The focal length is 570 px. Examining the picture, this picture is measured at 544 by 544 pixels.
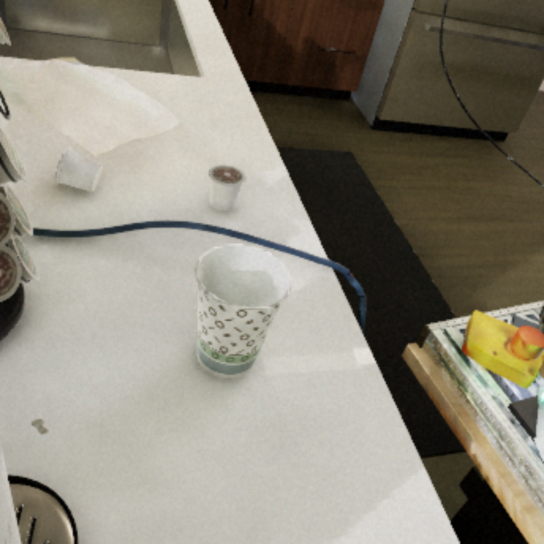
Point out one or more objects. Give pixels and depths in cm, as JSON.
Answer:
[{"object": "paper towel sheet", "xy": [70, 109], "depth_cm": 89.7}, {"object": "dark blue cable", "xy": [358, 288], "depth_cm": 74.2}]

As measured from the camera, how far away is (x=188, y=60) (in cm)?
126.8

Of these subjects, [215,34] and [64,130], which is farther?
[215,34]

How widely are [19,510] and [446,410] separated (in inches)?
21.18

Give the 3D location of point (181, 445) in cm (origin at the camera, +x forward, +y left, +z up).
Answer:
(50.3, 8.0, -15.3)

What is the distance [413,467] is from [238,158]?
544mm

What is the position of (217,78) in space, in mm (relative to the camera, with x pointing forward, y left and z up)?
(1103, 104, 372)

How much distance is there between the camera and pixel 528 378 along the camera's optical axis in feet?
2.362

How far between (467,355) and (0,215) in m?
0.586

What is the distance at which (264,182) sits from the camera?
0.856 meters

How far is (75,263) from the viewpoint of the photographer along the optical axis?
64.9 centimetres

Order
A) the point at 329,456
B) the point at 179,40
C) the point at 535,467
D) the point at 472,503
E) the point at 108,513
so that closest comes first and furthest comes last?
the point at 108,513
the point at 329,456
the point at 535,467
the point at 472,503
the point at 179,40

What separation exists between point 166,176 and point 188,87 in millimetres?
304

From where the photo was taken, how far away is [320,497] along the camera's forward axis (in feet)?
1.609

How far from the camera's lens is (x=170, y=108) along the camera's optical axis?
0.972m

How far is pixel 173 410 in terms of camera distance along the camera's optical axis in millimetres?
529

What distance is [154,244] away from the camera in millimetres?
700

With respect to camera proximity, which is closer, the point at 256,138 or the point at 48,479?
the point at 48,479
